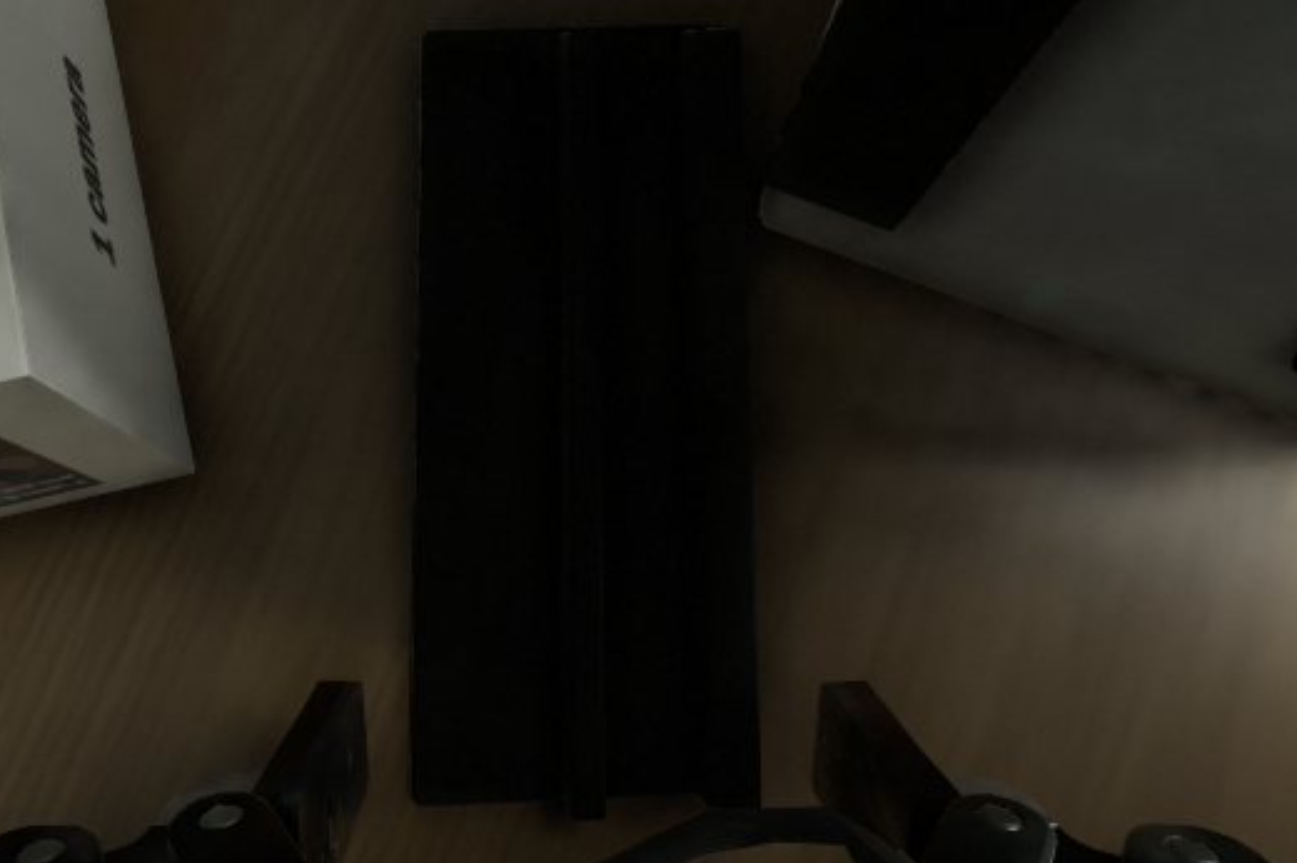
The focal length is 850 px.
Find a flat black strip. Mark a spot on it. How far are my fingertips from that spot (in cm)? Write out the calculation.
Where the fingertips would meet: pixel (589, 707), depth ~ 15.9 cm
Flat black strip: pixel (577, 687), depth ~ 15.9 cm
Forward = object depth - fingertip depth = 15.9 - 15.9 = 0.0 cm
Right of the fingertips ~ -0.2 cm
Down from the fingertips ~ -0.3 cm
Distance = sqrt(forward**2 + right**2 + down**2) = sqrt(0.0**2 + (-0.2)**2 + (-0.3)**2) = 0.4 cm
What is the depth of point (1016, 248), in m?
0.155
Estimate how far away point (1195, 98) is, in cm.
11.5
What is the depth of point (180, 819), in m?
0.101
